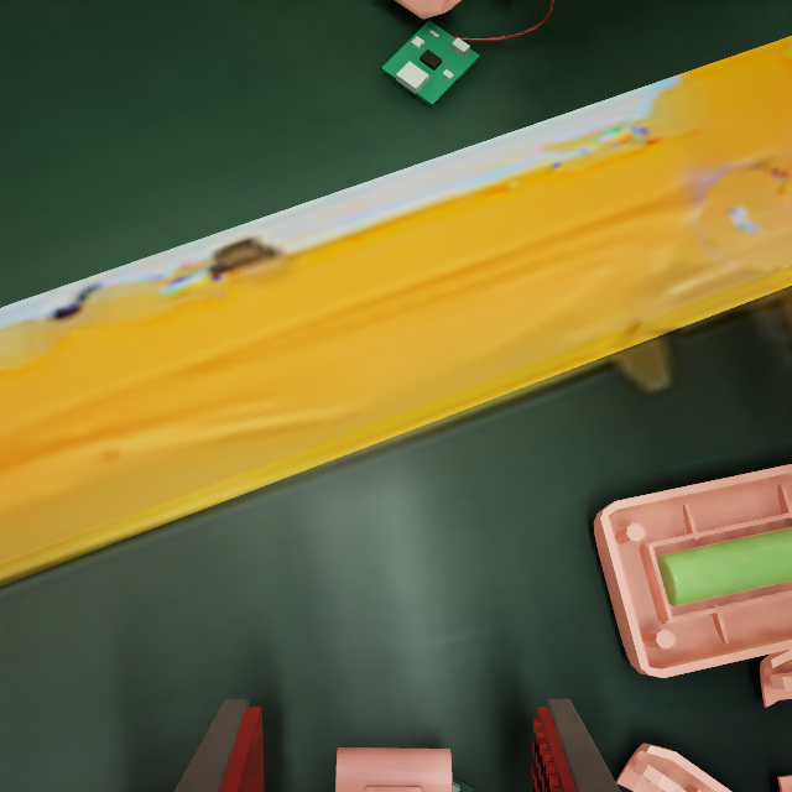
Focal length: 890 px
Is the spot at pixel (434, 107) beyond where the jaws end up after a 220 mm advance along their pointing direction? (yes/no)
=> No
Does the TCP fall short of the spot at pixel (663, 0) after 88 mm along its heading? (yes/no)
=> Yes
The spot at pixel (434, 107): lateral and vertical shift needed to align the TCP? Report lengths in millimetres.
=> The offset is 12 mm right and 147 mm up.
